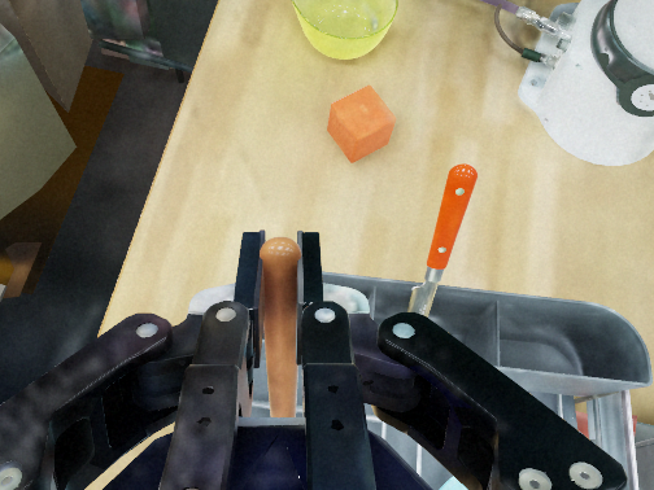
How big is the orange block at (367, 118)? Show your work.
Physical size: about 7.1 cm
Opposite edges: (332, 138), (389, 107)
Size in pixels = sqrt((389 - 332)^2 + (138 - 107)^2) = 65 px
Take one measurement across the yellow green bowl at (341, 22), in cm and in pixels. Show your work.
Physical size: about 11.3 cm
Opposite edges: (297, 15), (394, 15)
Size in pixels = 394 - 297 = 97 px
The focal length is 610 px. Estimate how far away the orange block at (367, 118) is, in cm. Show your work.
Distance from the camera = focal length * physical size / size in pixels = 610 * 7.1 / 65 = 66.6 cm
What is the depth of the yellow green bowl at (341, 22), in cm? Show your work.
Distance from the camera = focal length * physical size / size in pixels = 610 * 11.3 / 97 = 71.1 cm
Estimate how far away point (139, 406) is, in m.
0.149
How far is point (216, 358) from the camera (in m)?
0.133
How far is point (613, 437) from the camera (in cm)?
47.1
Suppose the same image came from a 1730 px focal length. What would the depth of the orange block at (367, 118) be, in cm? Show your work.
Distance from the camera = focal length * physical size / size in pixels = 1730 * 7.1 / 65 = 189.0 cm
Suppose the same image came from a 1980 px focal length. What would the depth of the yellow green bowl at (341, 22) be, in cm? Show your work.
Distance from the camera = focal length * physical size / size in pixels = 1980 * 11.3 / 97 = 230.7 cm
